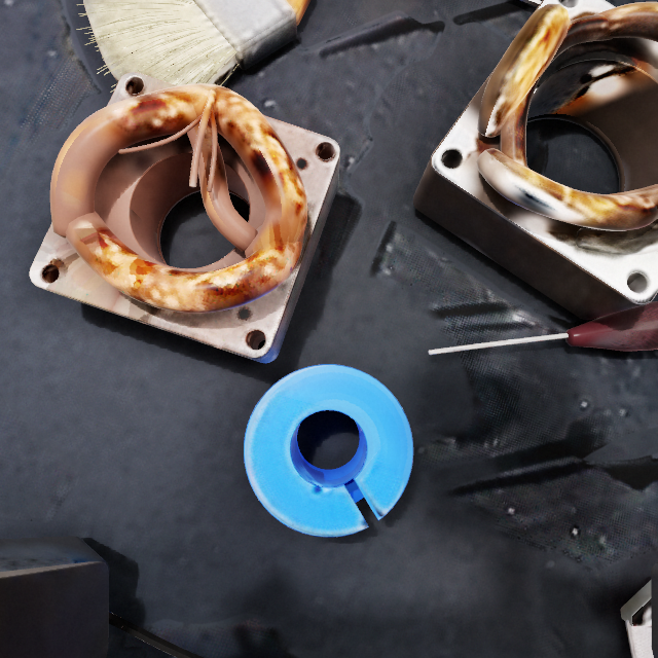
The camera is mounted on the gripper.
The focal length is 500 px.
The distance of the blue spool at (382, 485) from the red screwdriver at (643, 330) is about 10.5 cm.
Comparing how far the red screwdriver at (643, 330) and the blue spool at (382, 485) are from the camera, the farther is the red screwdriver.
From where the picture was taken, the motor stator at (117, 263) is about 13.9 cm away.
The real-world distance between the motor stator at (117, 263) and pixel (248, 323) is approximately 4.1 cm.
